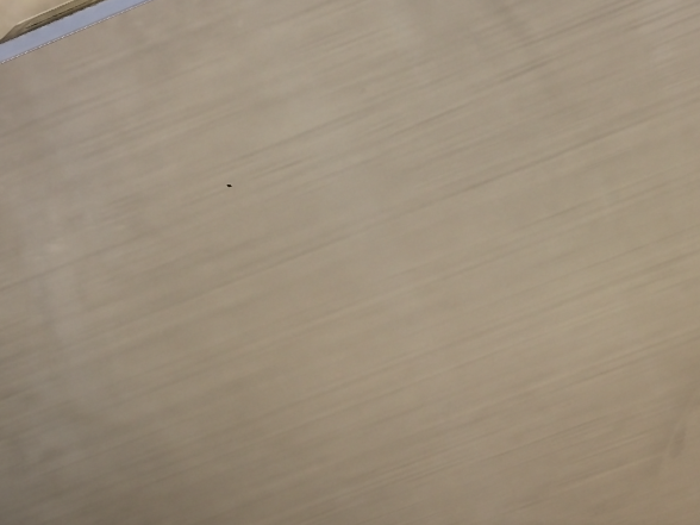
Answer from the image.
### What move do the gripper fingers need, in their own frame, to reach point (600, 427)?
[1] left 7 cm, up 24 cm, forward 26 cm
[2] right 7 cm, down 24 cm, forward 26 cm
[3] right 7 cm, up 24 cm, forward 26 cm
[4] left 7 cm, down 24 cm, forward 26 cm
2

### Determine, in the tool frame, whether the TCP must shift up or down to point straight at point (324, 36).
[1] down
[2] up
1

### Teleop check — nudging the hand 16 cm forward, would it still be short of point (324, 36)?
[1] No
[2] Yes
2

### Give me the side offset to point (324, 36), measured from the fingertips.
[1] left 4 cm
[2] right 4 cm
1

